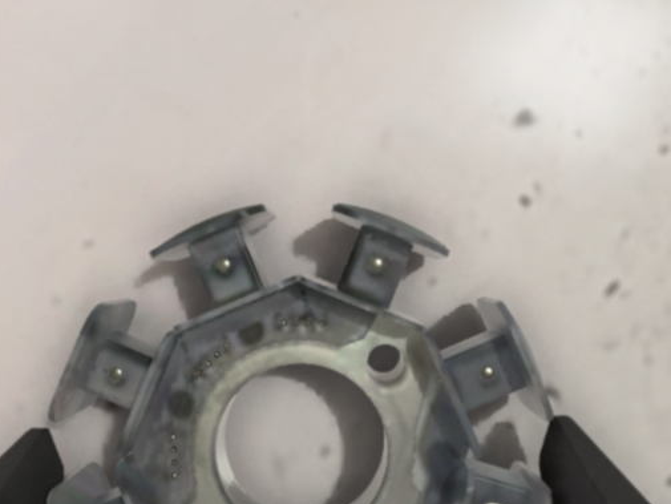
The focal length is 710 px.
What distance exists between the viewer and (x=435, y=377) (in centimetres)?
12.2

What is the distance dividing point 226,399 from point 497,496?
1.93 inches

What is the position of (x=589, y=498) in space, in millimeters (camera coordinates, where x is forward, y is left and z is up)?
(108, -38, -37)

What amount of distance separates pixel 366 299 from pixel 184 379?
0.034 meters

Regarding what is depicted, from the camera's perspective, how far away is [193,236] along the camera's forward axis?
0.382ft

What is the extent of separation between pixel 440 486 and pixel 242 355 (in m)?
0.040

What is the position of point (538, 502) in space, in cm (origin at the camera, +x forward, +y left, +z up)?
(11.8, -3.4, -4.1)

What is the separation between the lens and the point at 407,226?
4.84 inches

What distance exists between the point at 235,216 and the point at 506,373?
5.3 centimetres

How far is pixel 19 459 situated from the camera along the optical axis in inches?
4.55

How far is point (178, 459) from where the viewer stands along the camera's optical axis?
12.2 centimetres

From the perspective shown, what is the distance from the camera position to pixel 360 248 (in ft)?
0.401

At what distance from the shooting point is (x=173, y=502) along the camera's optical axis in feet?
0.400

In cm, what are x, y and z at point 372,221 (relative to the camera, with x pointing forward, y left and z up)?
(11.6, -0.6, 0.5)

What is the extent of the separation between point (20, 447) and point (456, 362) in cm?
7.5

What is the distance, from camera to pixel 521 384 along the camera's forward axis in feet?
0.398

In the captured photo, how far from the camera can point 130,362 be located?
0.122 meters
